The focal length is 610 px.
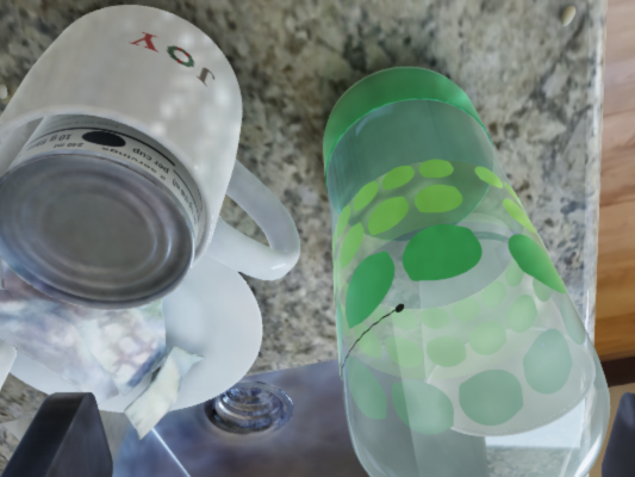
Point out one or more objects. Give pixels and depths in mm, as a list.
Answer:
- white container (184, 99): 240 mm
- green bottle (461, 353): 162 mm

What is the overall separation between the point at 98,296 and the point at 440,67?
20.0 cm

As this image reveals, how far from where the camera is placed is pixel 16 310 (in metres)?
0.357

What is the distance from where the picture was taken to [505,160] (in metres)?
0.350

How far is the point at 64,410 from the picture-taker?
95 mm

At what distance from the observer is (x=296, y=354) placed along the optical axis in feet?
1.489

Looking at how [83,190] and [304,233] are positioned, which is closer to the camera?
[83,190]

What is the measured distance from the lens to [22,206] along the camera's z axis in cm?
22.5

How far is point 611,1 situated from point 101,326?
1153 millimetres

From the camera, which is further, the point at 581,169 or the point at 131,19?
the point at 581,169

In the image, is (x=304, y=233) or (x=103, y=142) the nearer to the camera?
(x=103, y=142)

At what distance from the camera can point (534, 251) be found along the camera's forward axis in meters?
0.199

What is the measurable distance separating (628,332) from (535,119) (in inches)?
64.73

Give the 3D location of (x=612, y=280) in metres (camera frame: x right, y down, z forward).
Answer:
(0.795, 0.114, 1.610)

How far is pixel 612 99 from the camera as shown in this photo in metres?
1.278

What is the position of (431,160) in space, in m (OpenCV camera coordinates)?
(0.044, -0.030, 0.232)

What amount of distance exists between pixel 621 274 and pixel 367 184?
62.10 inches

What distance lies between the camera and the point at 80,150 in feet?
0.686
